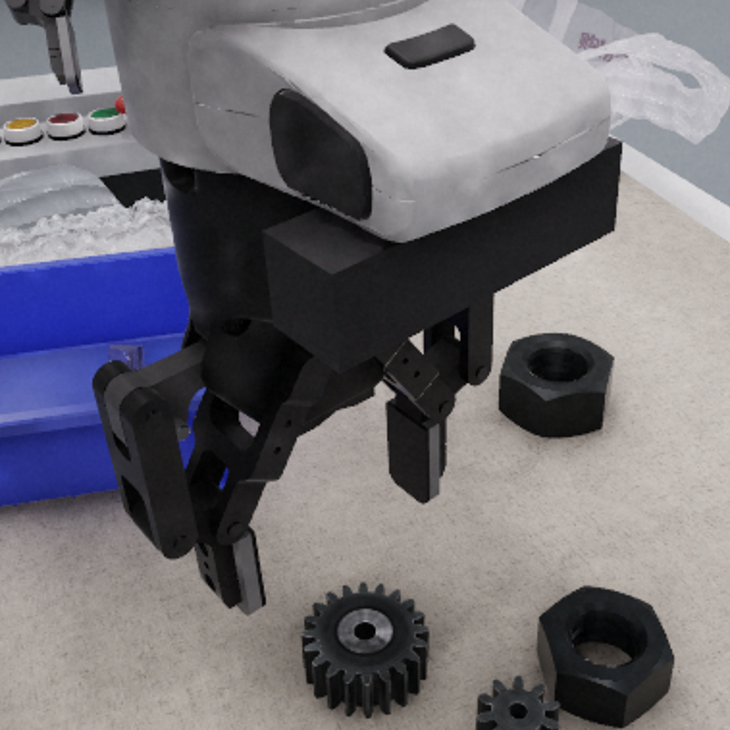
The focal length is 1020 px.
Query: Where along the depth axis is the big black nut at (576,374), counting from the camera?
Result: 21.8 inches.
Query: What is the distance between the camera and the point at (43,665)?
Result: 16.9 inches.
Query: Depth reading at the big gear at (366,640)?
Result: 16.1 inches.
